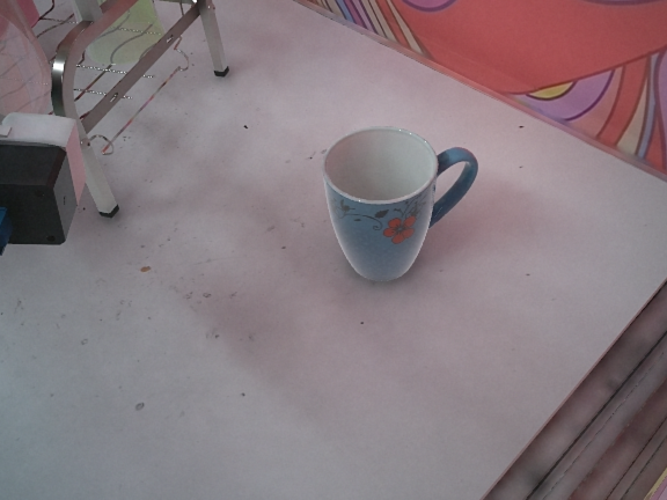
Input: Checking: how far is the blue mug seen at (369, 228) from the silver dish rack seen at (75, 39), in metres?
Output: Around 0.265 metres
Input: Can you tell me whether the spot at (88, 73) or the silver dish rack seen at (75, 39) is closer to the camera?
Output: The silver dish rack seen at (75, 39)
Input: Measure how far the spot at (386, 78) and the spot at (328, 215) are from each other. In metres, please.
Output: Around 0.213 metres
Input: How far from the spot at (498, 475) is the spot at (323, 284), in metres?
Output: Around 0.192 metres
